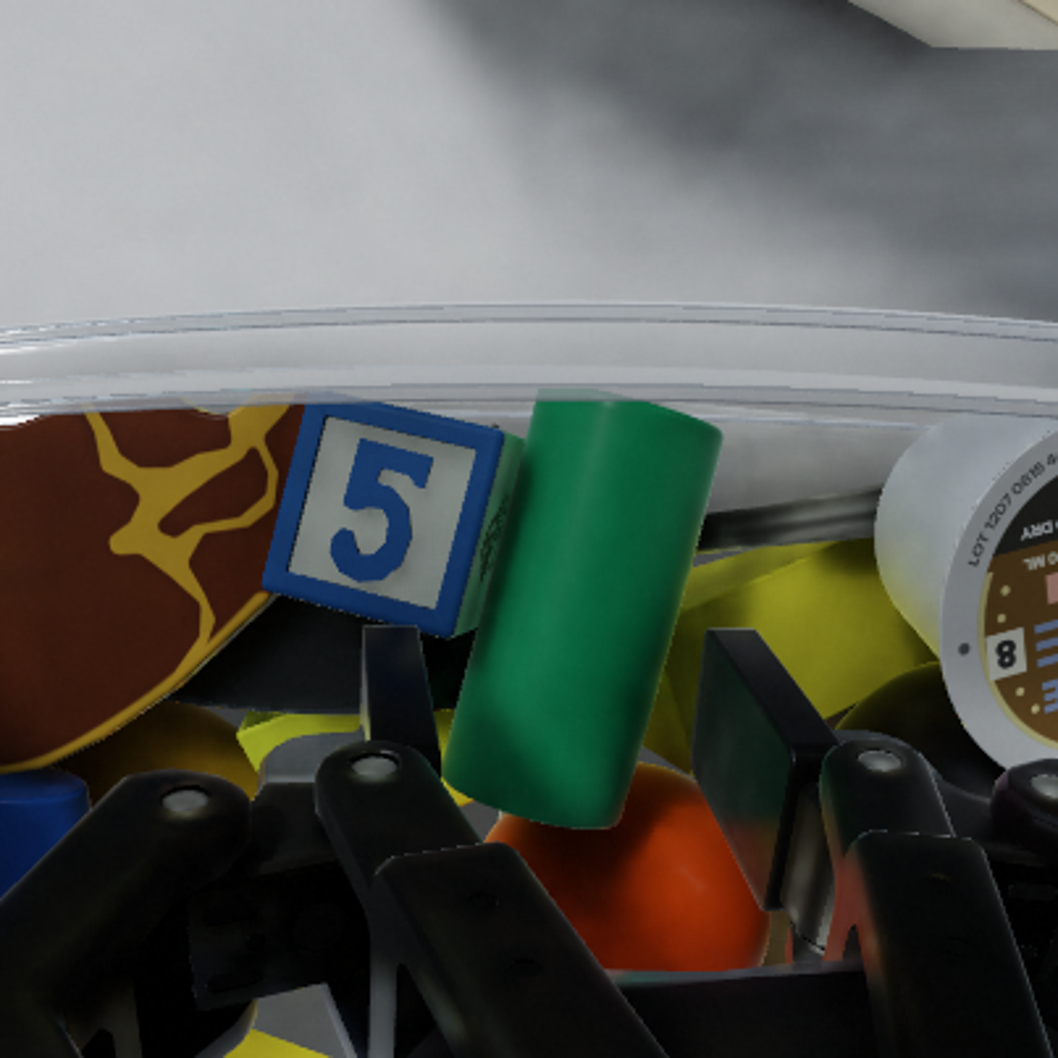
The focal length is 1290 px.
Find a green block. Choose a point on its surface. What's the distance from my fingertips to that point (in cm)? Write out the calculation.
Where the fingertips would meet: pixel (555, 694), depth ≈ 17.4 cm
Green block: pixel (581, 534), depth ≈ 17.4 cm
Ahead = object depth - fingertip depth = 17.4 - 17.4 = 0.0 cm
Right of the fingertips ≈ 0.4 cm
Down from the fingertips ≈ -2.2 cm
Total distance = √(ahead² + right² + down²) = √(0.0² + 0.4² + (-2.2)²) = 2.2 cm
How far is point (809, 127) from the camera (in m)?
0.194
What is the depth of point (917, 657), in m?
0.206
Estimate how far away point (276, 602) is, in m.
0.216
